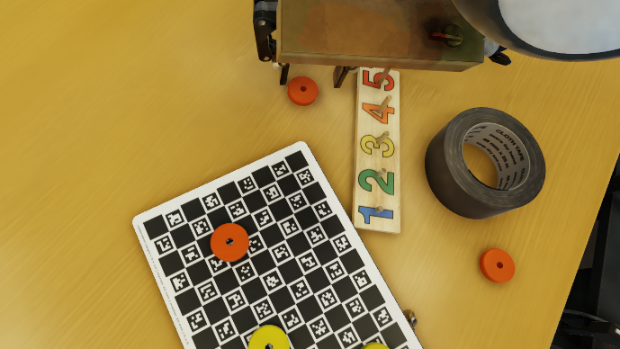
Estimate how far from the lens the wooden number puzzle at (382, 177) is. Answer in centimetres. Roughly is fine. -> Approx. 39 centimetres
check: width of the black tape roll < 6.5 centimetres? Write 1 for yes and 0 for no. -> 0
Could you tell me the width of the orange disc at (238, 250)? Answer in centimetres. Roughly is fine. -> Approx. 4 centimetres
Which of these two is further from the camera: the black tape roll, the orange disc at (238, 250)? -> The black tape roll
